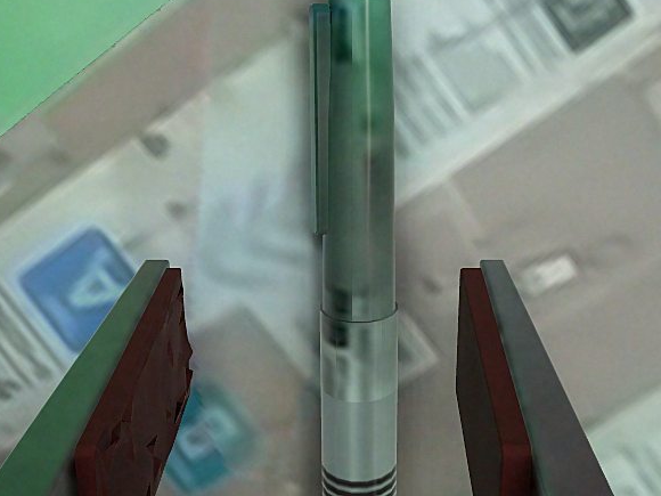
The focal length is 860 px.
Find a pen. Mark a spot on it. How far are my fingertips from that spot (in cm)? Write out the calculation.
Where the fingertips would meet: pixel (325, 329), depth ≈ 13.0 cm
Pen: pixel (360, 423), depth ≈ 15.6 cm
Forward = object depth - fingertip depth = 15.6 - 13.0 = 2.6 cm
Right of the fingertips ≈ 0.5 cm
Down from the fingertips ≈ 2.2 cm
Distance = √(forward² + right² + down²) = √(2.6² + 0.5² + 2.2²) = 3.4 cm
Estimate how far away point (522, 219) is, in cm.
16.2
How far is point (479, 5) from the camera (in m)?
0.154
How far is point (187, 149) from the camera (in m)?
0.159
